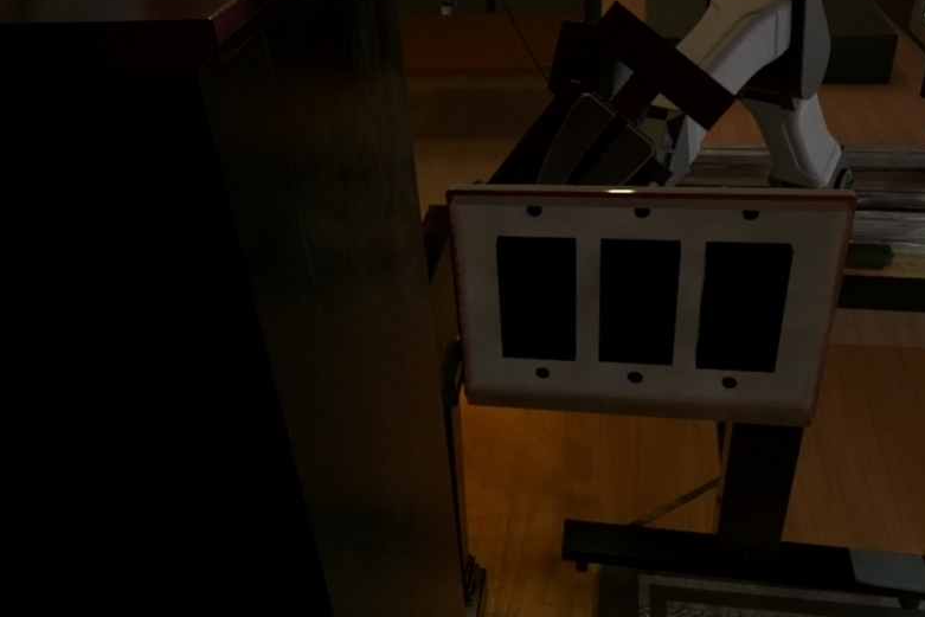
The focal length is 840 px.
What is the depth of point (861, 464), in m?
1.772
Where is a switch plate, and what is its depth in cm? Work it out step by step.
Location: (604, 335)
Edges: (456, 300), (836, 308)
Size in pixels = sqrt((836 - 456)^2 + (308 - 300)^2) = 380 px
Real size: about 17.4 cm
Distance from the camera = focal length * real size / size in pixels = 840 * 17.4 / 380 = 38.5 cm
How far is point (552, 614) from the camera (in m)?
1.543
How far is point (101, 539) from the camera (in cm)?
65.0
